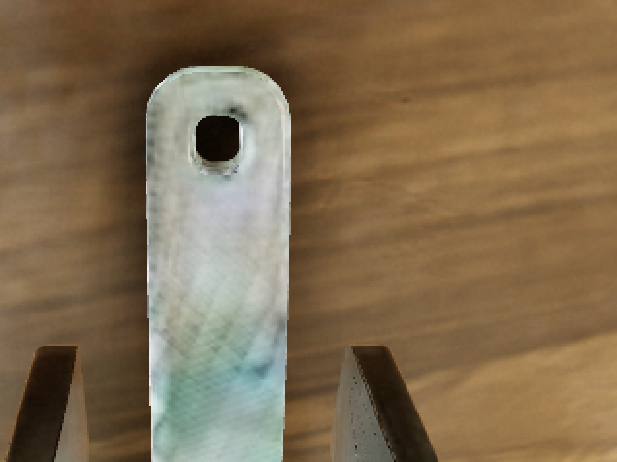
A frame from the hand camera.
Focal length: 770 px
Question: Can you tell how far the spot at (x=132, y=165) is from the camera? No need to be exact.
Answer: 5 inches

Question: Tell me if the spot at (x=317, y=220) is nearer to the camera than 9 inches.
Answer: yes

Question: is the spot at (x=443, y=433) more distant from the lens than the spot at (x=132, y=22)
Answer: yes

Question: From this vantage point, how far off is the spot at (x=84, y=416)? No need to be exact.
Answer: 4 inches

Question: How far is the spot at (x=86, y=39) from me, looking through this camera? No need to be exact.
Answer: 4 inches

